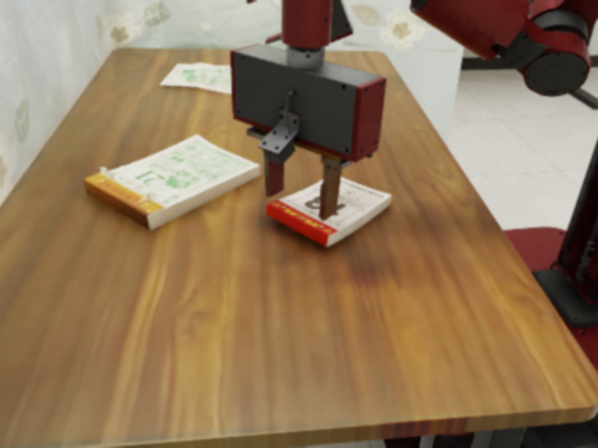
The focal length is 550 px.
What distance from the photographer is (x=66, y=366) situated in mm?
478

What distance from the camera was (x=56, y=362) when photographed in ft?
1.581

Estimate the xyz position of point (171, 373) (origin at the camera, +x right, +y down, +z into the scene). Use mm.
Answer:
(-106, 126, 471)

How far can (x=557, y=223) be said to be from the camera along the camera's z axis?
203.0 centimetres

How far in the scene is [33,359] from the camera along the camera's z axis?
486 millimetres

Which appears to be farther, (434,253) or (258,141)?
(258,141)

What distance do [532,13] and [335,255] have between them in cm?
34.6

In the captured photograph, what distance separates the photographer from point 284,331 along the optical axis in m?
0.513

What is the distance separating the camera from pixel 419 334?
1.673 feet

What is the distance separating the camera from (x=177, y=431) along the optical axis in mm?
425

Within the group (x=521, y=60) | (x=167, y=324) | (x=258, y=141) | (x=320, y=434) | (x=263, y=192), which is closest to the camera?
(x=320, y=434)

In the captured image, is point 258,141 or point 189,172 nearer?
point 189,172

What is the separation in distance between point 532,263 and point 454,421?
3.028ft

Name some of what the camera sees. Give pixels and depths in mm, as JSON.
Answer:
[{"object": "green printed paper", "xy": [181, 71], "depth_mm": 1105}]

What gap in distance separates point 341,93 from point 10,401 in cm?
37.1

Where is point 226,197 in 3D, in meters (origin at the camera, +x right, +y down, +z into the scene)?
(-0.092, -0.034, 0.713)

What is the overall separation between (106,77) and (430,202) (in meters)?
0.694

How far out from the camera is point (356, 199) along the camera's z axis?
68.6 centimetres
